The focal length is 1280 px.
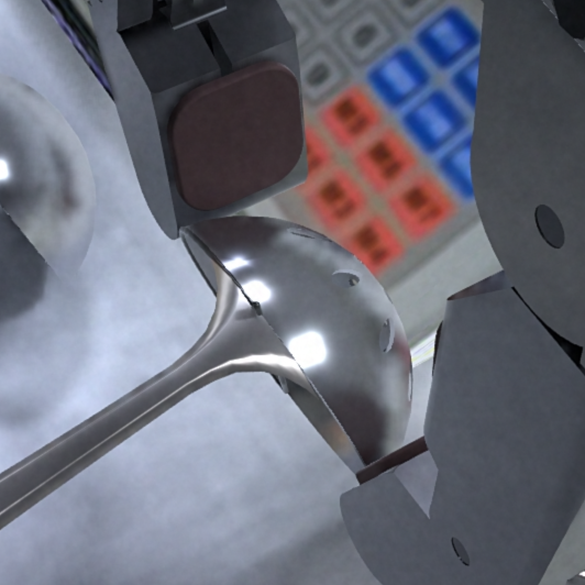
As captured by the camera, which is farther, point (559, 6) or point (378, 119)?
point (378, 119)

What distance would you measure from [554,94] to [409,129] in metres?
0.26

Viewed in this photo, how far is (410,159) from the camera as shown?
37.9 cm

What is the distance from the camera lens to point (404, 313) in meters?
0.37

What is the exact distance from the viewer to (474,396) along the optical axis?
0.17m

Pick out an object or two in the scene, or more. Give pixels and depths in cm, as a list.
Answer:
- silver solid ladle (26,145): 33.4 cm
- silver slotted ladle (350,353): 24.3 cm

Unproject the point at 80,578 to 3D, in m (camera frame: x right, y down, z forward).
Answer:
(-0.056, 0.076, 0.340)

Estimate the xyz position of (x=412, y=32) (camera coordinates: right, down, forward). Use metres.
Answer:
(0.036, -0.078, 0.385)

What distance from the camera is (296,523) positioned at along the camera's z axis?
1.210 feet

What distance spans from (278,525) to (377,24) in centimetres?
15.2

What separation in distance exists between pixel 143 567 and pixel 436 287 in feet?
0.38

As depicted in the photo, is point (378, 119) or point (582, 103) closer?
point (582, 103)

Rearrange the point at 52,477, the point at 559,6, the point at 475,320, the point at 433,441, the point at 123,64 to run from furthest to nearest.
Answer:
the point at 123,64
the point at 52,477
the point at 433,441
the point at 475,320
the point at 559,6

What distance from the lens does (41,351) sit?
0.38 m

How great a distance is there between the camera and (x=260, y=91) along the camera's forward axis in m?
0.26

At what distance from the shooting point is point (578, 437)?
148 millimetres

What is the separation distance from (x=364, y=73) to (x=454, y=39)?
0.03 meters

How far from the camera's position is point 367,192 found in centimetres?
38.2
